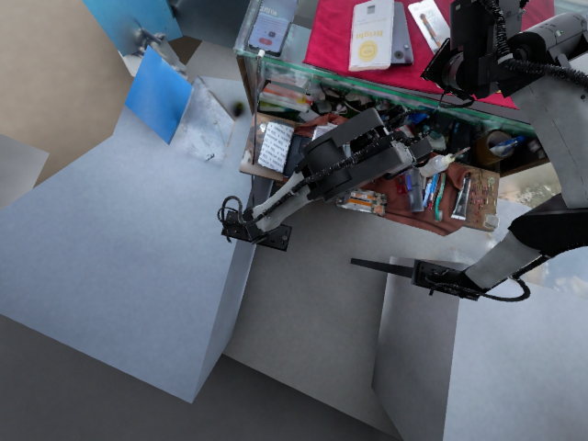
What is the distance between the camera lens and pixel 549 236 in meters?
0.304

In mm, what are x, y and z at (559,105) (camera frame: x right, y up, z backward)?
(329, 143, -250)

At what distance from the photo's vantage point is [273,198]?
41.1 cm

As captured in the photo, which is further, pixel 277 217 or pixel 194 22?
pixel 194 22

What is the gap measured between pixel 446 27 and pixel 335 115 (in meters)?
0.329

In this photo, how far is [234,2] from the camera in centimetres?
139.2

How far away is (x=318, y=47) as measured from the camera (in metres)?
0.489

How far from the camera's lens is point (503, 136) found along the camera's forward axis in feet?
2.182

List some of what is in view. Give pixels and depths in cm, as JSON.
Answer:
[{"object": "white lcd box", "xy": [365, 28], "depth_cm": 47.7}, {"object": "opened smartphone", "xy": [355, 198], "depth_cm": 65.4}, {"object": "charging phone", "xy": [264, 28], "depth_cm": 47.9}, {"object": "reddish-brown work cloth", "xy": [396, 207], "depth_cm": 66.2}]

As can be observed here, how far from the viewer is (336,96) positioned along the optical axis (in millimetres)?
684

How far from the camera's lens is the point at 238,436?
1.322 m

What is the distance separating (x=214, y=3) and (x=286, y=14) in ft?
4.955

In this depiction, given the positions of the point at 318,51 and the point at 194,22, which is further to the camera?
the point at 194,22

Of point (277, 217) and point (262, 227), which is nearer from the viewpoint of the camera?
point (277, 217)

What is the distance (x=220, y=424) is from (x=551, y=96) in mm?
2009

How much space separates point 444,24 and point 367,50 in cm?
23.4

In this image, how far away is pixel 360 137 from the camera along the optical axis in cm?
30.8

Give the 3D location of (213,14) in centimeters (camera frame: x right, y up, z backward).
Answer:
(-60.0, 154.0, -150.9)
